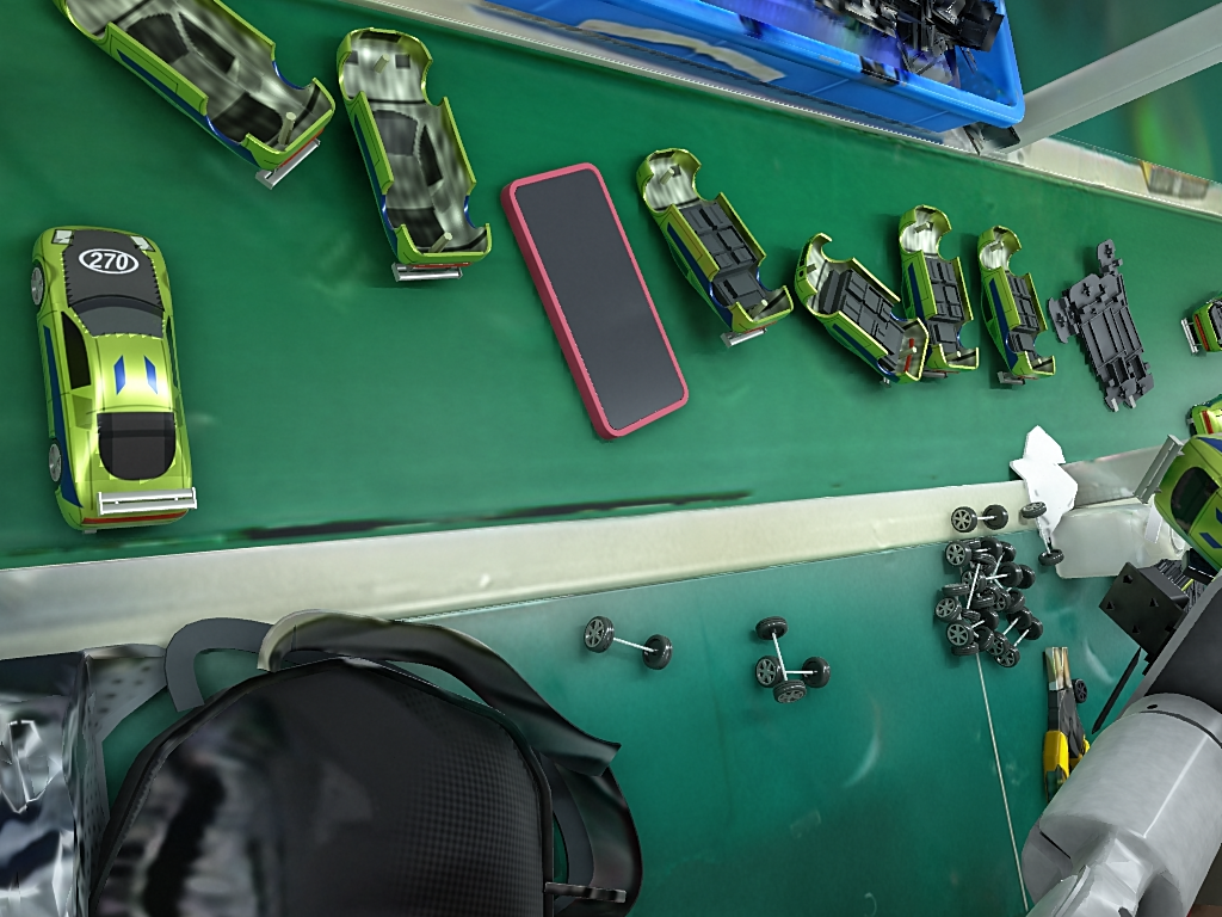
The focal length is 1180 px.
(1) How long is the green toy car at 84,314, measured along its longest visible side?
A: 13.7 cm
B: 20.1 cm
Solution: A
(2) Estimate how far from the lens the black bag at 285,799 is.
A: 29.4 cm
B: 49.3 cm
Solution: B
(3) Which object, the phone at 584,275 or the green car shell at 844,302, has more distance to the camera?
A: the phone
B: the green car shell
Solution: B
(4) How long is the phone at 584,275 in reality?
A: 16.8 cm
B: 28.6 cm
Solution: A
